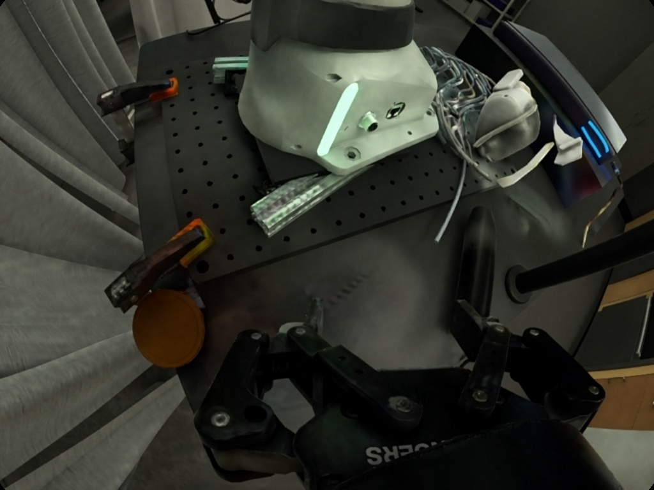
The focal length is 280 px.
How far do the fingertips need to slide left or right to match up with the black cylinder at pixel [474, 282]?
0.105 m to the right, roughly.
How far do the fingertips need to slide left or right to match up with the spot at pixel [288, 263]?
0.076 m to the left, roughly.
How far do the fingertips need to slide left or right to match up with the round orange lid near [163, 311]?
0.177 m to the left, roughly.
How far do the fingertips need to slide left or right to match up with the white headset near [502, 133]?
0.194 m to the right, roughly.
How far do the fingertips need to slide left or right to match up with the spot at pixel [433, 272]?
0.071 m to the right, roughly.
